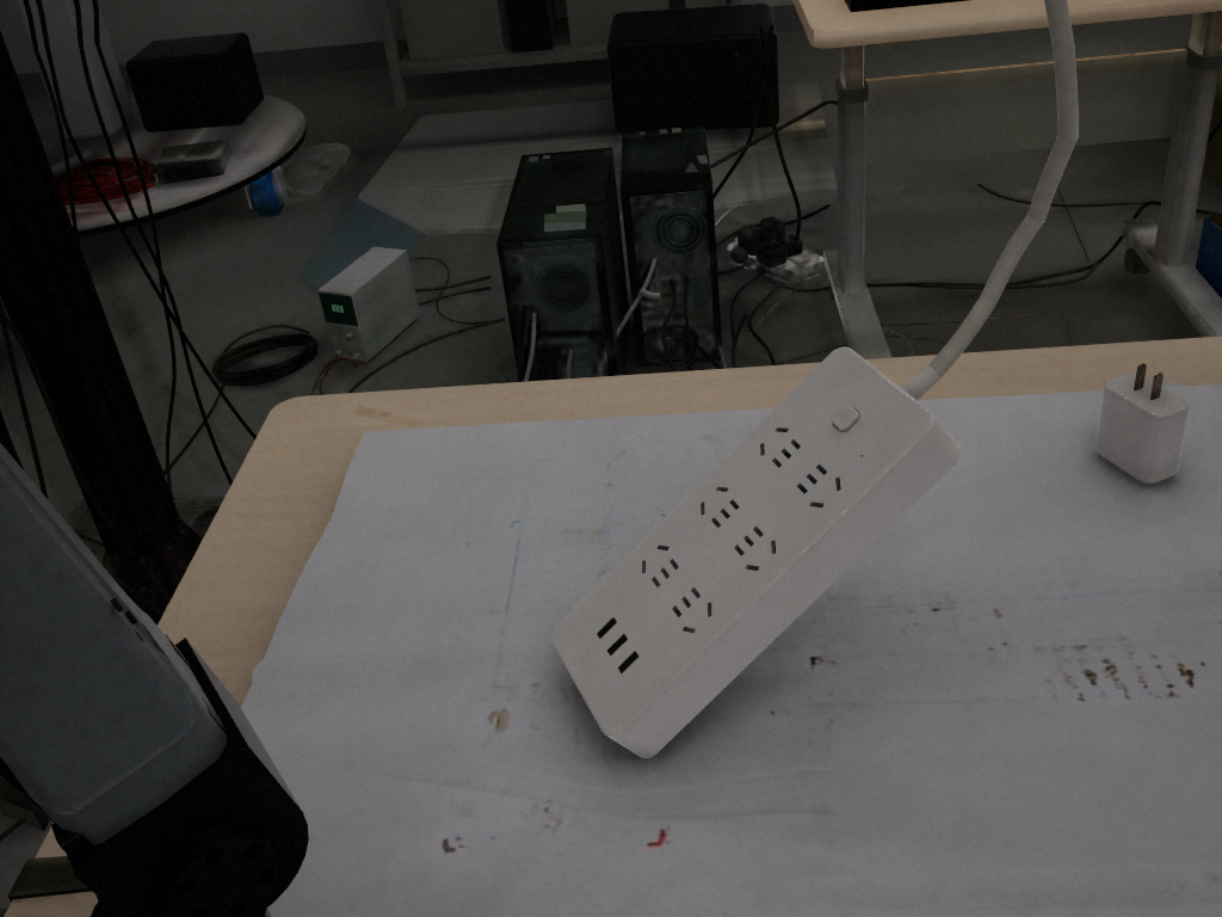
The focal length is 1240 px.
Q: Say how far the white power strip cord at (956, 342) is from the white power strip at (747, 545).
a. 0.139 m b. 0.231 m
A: a. 0.139 m
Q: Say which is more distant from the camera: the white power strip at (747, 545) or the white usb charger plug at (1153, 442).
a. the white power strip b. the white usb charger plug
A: b. the white usb charger plug
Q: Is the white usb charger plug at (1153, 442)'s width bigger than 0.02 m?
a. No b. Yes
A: b. Yes
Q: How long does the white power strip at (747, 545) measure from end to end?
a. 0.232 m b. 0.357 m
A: a. 0.232 m
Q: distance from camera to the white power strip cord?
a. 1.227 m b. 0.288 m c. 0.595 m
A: c. 0.595 m
